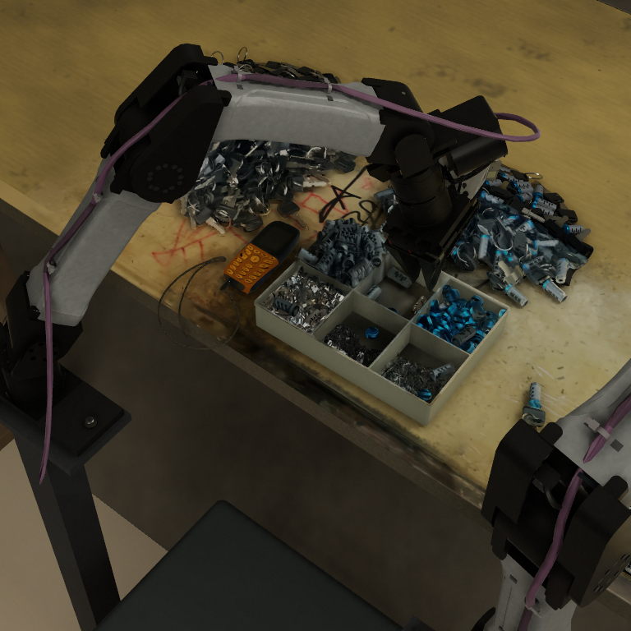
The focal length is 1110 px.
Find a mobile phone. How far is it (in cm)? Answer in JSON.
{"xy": [259, 264], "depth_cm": 140.0}
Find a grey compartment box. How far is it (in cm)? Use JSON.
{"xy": [391, 335], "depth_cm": 134.9}
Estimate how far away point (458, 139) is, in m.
1.16
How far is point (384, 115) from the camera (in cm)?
108.6
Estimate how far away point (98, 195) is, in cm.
107.2
